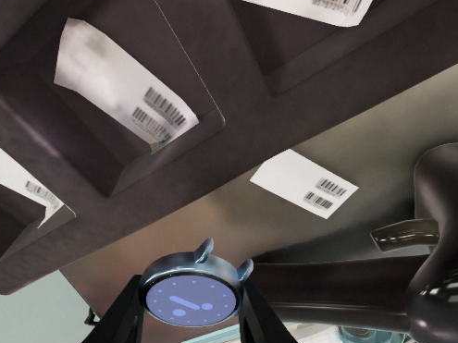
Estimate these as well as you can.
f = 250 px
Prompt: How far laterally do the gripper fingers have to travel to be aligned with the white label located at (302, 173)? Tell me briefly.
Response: Just about 6.4 centimeters right.

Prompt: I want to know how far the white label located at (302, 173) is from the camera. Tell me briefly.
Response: Somewhere near 14.6 centimeters.

